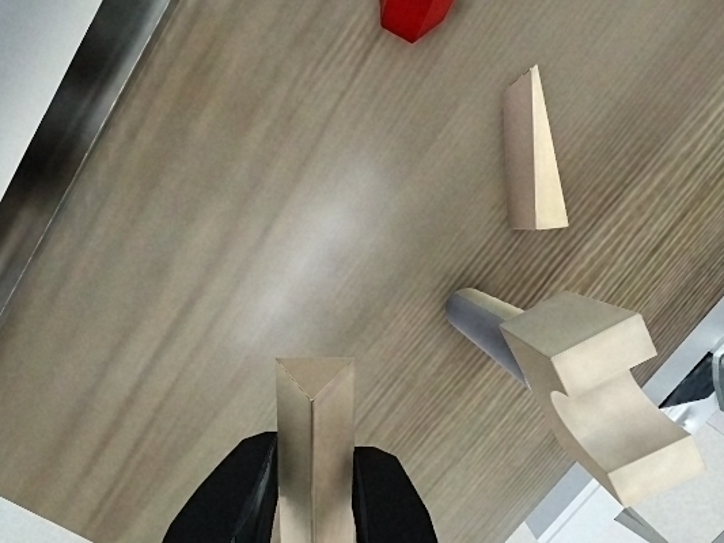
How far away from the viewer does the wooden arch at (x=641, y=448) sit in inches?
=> I'd say 4.2 in.
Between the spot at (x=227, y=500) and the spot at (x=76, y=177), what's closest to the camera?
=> Looks like the spot at (x=227, y=500).
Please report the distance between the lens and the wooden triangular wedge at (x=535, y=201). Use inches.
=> It's roughly 7.1 in from the lens.
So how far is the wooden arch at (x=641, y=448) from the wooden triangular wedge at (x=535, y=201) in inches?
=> I get 4.9 in.
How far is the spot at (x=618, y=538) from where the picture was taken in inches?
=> Estimated at 12.6 in.
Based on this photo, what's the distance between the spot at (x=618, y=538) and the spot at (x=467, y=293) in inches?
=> I'd say 13.2 in.
